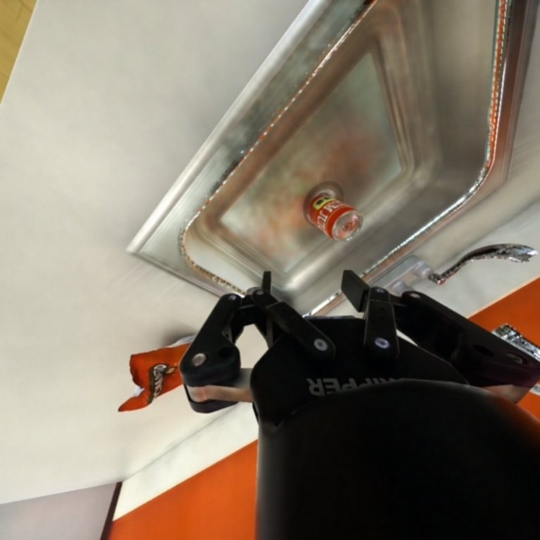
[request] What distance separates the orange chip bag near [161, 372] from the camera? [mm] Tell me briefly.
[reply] Roughly 281 mm from the viewpoint.
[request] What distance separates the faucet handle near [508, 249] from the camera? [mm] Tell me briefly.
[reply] Roughly 261 mm from the viewpoint.
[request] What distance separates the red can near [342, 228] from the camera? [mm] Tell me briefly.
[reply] Roughly 277 mm from the viewpoint.
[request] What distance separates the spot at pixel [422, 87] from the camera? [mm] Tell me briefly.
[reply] Roughly 256 mm from the viewpoint.
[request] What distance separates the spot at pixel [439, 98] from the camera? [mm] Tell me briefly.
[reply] Roughly 253 mm from the viewpoint.
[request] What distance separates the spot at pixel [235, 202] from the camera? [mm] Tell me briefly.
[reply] Roughly 309 mm from the viewpoint.
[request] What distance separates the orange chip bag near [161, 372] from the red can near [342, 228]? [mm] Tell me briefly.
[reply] The distance is about 377 mm.
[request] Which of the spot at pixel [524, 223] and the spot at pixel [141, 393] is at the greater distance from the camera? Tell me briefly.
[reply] The spot at pixel [524, 223] is deeper.
